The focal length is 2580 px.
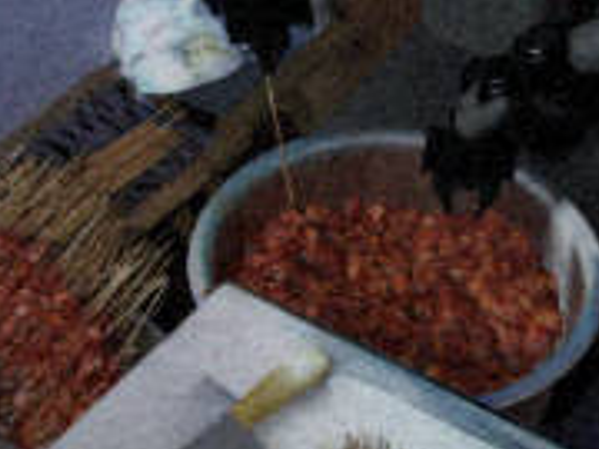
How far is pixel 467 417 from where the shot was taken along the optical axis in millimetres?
2577

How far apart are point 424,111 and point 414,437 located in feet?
2.969

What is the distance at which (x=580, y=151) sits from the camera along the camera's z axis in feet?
10.939

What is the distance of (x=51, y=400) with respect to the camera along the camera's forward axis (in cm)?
283.4

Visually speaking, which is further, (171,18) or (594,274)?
(171,18)

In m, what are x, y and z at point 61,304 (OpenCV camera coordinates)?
(-0.269, 0.090, 2.922)

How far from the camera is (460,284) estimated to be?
2.951 metres

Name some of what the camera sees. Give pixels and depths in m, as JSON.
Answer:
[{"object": "white plastic bag", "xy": [148, 11], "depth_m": 3.310}]

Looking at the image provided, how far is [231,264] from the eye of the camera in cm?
294.3

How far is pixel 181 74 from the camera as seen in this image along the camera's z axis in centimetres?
333.7

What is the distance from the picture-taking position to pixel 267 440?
100.34 inches

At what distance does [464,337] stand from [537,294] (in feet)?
0.329

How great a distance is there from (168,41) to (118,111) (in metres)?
0.111

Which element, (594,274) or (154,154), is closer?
(594,274)

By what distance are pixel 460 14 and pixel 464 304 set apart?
380 mm

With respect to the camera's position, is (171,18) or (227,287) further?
(171,18)

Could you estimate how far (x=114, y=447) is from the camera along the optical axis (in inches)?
99.92

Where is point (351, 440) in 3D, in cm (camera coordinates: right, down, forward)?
(5.1, 21.3, 253.9)
